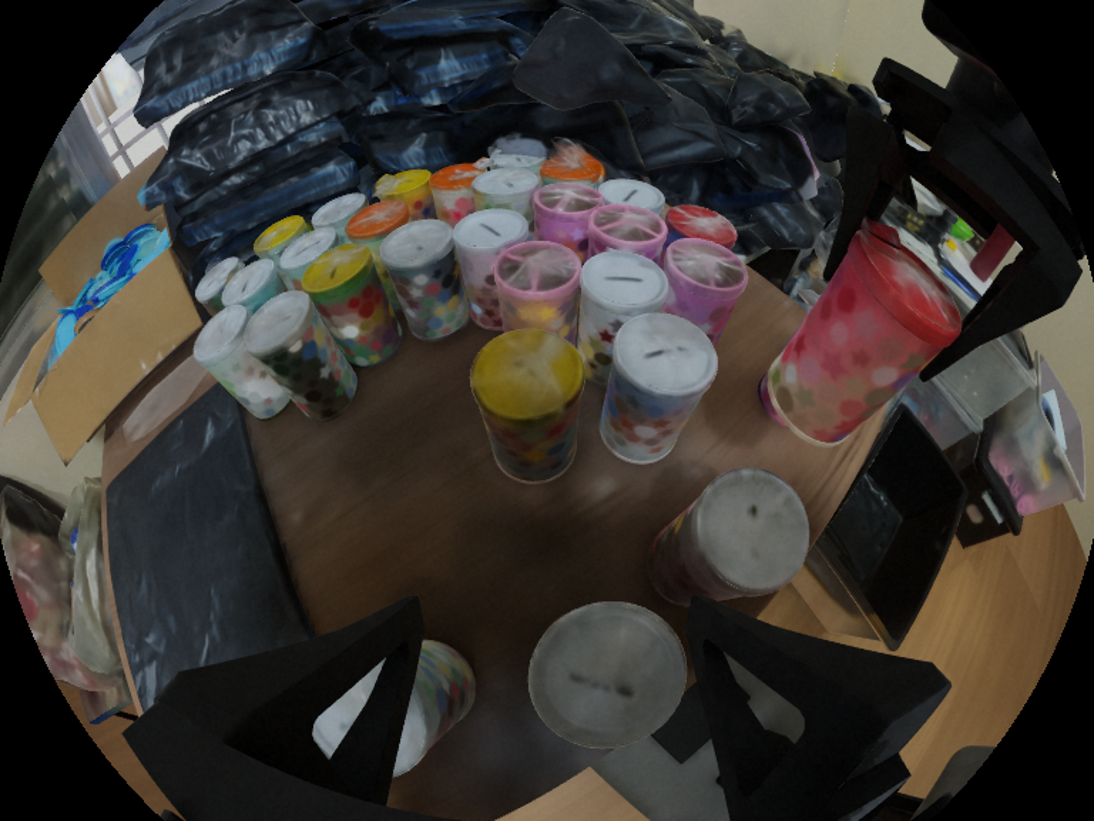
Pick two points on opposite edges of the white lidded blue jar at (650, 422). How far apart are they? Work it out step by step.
Real size ≈ 5.5 cm
Edges: (604, 403), (679, 434)
Size in the image = √((679 - 604)² + (434 - 403)²) = 81 px
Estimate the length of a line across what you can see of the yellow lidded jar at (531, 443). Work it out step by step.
Real size ≈ 5.4 cm
Edges: (492, 448), (576, 439)
Size in the image = √((576 - 492)² + (448 - 439)²) = 84 px
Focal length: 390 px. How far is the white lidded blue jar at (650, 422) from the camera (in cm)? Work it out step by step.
Depth = focal length × real size / size in the image = 390 × 5.5 / 81 = 26.5 cm
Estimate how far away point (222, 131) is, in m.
0.22
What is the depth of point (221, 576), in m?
0.21
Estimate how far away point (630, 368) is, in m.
0.21
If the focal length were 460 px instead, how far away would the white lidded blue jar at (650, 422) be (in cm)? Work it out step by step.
Depth = focal length × real size / size in the image = 460 × 5.5 / 81 = 31.2 cm
